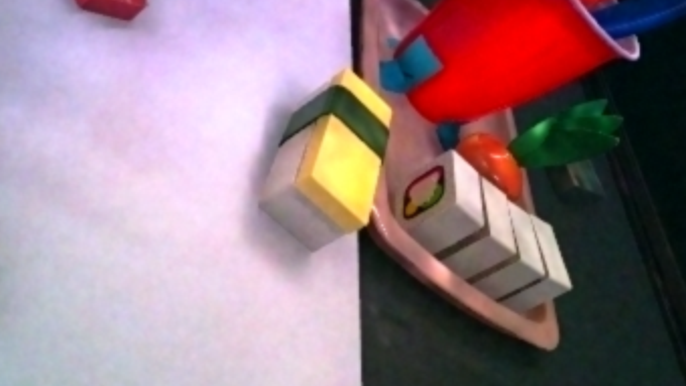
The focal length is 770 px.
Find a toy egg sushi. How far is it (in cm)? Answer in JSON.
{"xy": [352, 142], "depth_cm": 31.6}
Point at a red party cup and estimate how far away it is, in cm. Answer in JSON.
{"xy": [525, 25], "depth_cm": 40.6}
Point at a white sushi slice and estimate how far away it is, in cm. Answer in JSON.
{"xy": [448, 207], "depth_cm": 35.1}
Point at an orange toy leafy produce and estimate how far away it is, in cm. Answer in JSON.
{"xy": [503, 160], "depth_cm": 42.1}
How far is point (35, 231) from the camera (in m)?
0.227
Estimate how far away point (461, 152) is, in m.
0.427
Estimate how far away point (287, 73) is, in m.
0.373
